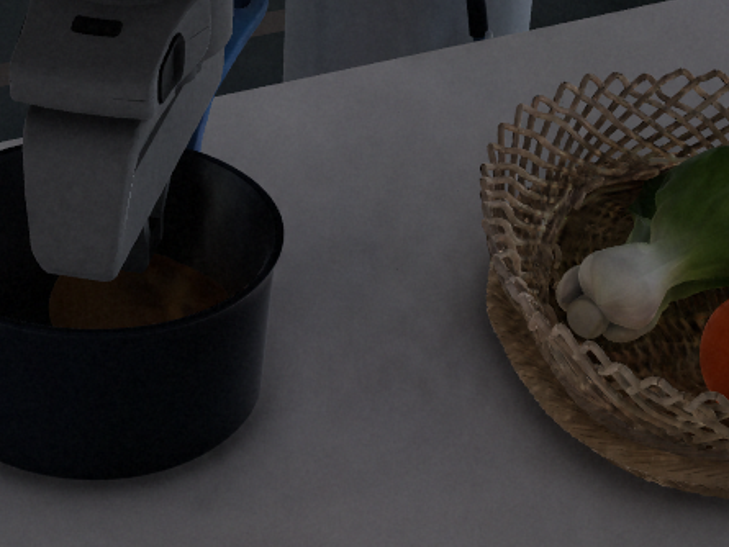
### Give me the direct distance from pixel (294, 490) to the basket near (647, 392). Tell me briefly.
6.5 in or so.

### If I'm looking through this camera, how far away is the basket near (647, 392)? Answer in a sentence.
I'd estimate 41.8 in.

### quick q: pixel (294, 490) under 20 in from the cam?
No

